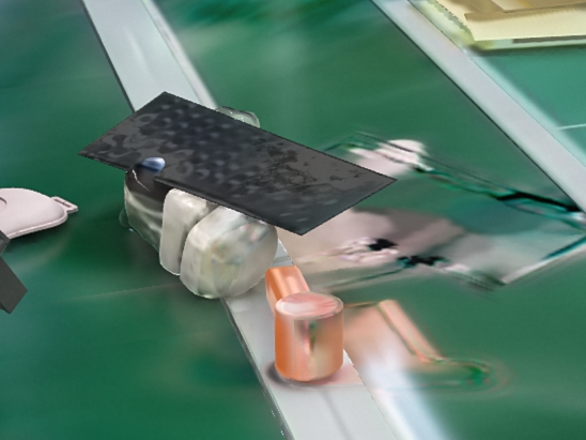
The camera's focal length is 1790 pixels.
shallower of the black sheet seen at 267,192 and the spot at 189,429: The spot at 189,429
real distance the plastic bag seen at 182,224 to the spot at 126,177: 0.09 metres
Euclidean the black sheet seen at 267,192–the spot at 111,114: 0.47 metres
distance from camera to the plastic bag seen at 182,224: 1.59 metres
